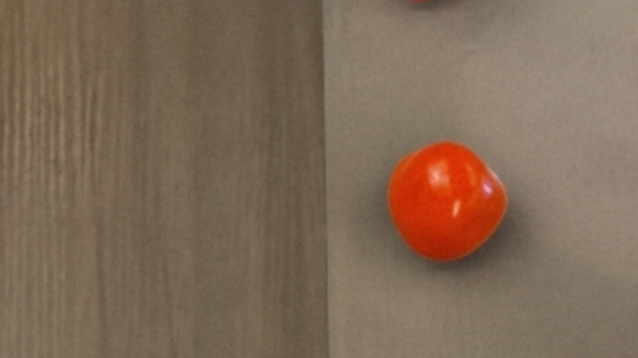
<question>The red tomato at x=429, y=211: less than 6.1 ft from camera?
(a) Yes
(b) No</question>
<answer>(a)</answer>
<question>So how far away from us is the surface at x=218, y=336 in this picture?
(a) 4 ft
(b) 3 ft</question>
<answer>(a)</answer>
<question>Checking: how far is the surface at x=453, y=281 from my camera right now? Roughly is fine.</question>
<answer>4 ft</answer>
<question>Is the surface at x=158, y=136 less than 10 ft away from where the picture was taken?
(a) Yes
(b) No</question>
<answer>(a)</answer>
<question>Could you estimate how far the surface at x=81, y=185 is from the camera?
(a) 4 ft
(b) 3 ft</question>
<answer>(a)</answer>
<question>Tell me how far into the scene the surface at x=484, y=0 sits, measured from the camera.
(a) 2 ft
(b) 4 ft</question>
<answer>(b)</answer>
<question>Now determine: the surface at x=2, y=57 or the surface at x=626, y=238, which is farther from the camera?
(a) the surface at x=626, y=238
(b) the surface at x=2, y=57</question>
<answer>(b)</answer>
